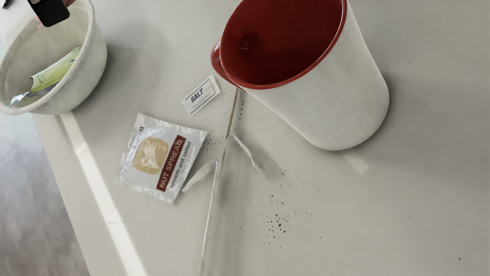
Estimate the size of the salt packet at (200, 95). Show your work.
True size ≈ 3.9 cm
Edge pixels: (185, 109), (216, 82)
Apparent size = √((216 − 185)² + (109 − 82)²) = 41 px
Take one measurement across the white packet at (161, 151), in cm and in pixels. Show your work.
True size ≈ 6.9 cm
Edge pixels: (146, 194), (171, 123)
Apparent size = √((171 − 146)² + (194 − 123)²) = 75 px
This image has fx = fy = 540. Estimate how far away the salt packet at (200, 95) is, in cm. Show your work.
Depth = focal length × true size ÷ apparent size = 540 × 3.9 ÷ 41 = 51.4 cm
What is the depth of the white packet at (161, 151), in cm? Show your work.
Depth = focal length × true size ÷ apparent size = 540 × 6.9 ÷ 75 = 49.7 cm
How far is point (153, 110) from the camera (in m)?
0.535
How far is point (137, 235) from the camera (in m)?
0.472
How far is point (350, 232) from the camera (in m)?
0.370
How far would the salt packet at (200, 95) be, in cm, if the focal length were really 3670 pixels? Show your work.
Depth = focal length × true size ÷ apparent size = 3670 × 3.9 ÷ 41 = 349.1 cm
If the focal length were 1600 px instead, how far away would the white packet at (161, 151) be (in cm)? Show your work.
Depth = focal length × true size ÷ apparent size = 1600 × 6.9 ÷ 75 = 147.2 cm
